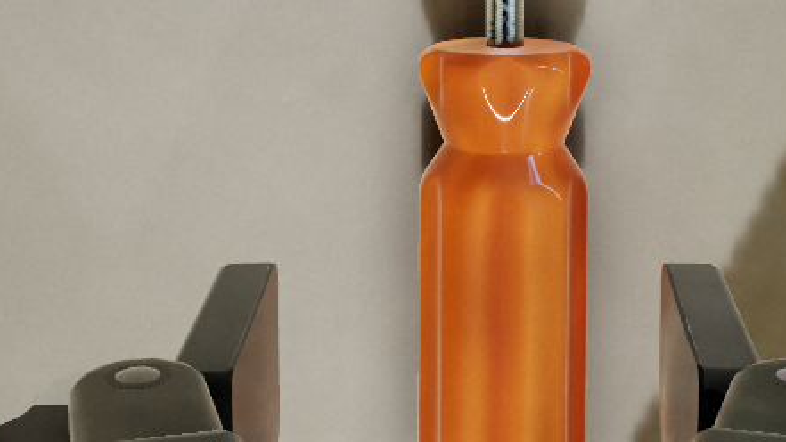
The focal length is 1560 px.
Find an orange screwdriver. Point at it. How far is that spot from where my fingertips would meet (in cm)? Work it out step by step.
Where the fingertips would meet: pixel (470, 343), depth ≈ 18.6 cm
Orange screwdriver: pixel (512, 189), depth ≈ 26.4 cm
Forward = object depth − fingertip depth = 26.4 − 18.6 = 7.8 cm
Right of the fingertips ≈ 0.7 cm
Down from the fingertips ≈ -1.2 cm
Distance = √(forward² + right² + down²) = √(7.8² + 0.7² + (-1.2)²) = 7.9 cm
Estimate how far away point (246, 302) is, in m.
0.166
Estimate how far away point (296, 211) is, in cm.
29.4
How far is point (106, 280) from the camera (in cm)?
29.6
